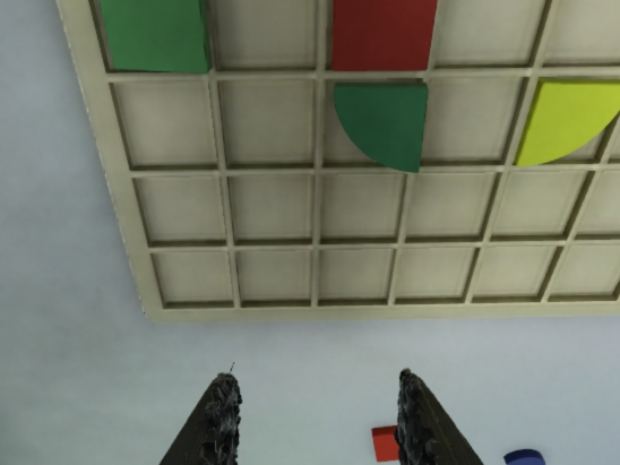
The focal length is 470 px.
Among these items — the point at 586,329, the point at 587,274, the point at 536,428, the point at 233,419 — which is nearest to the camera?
the point at 233,419

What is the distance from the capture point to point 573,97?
0.443 feet

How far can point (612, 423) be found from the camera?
245 mm

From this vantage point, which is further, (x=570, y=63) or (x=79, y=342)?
(x=79, y=342)

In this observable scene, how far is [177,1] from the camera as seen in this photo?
116 mm

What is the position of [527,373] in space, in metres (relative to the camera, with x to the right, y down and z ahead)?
(0.101, 0.065, 0.219)

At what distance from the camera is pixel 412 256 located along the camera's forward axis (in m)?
0.17

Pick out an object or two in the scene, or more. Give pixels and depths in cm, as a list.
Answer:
- blue tile (518, 461): 25.5 cm
- green quarter circle tile (390, 127): 13.6 cm
- yellow quarter circle tile (552, 134): 14.1 cm

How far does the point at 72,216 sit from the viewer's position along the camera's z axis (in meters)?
0.16

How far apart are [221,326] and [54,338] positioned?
71 millimetres

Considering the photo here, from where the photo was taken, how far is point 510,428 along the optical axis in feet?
0.80

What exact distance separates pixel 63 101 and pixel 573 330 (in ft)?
0.69

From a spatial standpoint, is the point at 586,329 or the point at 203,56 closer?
the point at 203,56

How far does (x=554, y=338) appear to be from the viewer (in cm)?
20.5

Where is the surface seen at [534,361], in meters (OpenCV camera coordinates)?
(0.101, 0.058, 0.214)

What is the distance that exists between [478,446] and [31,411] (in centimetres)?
22.9

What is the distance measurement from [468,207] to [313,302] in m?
0.07

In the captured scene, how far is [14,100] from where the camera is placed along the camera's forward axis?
0.454 feet
